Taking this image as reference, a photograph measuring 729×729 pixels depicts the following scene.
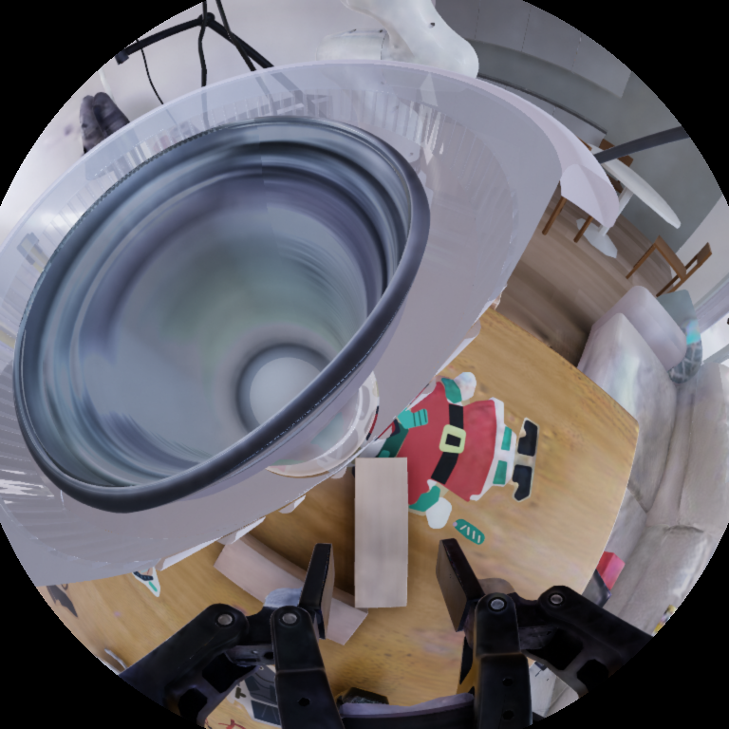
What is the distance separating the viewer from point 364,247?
2.37 inches

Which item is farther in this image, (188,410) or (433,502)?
(433,502)

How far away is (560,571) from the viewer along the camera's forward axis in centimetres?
10.2

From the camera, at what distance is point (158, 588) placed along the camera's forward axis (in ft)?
0.31

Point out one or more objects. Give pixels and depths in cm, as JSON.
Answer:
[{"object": "patterned cushion", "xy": [672, 373], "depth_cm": 77.4}, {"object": "wooden block", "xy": [385, 545], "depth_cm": 10.5}, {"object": "round container", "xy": [297, 251], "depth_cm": 9.2}]

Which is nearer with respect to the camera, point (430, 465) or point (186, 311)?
point (186, 311)

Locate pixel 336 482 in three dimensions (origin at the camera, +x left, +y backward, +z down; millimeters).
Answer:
(14, -130, 60)

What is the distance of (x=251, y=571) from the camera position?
0.318ft

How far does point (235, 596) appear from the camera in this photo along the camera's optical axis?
101 mm

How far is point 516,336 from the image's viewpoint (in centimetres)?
16.5

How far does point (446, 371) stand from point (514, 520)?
97mm

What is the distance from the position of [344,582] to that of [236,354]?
0.442 ft

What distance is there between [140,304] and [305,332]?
86mm

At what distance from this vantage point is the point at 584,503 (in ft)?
0.39

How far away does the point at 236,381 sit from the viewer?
0.477 ft

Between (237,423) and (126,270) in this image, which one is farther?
(237,423)

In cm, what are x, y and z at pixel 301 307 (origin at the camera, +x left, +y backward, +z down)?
(3.0, -12.4, -2.7)

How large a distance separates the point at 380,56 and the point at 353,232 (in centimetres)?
41.5
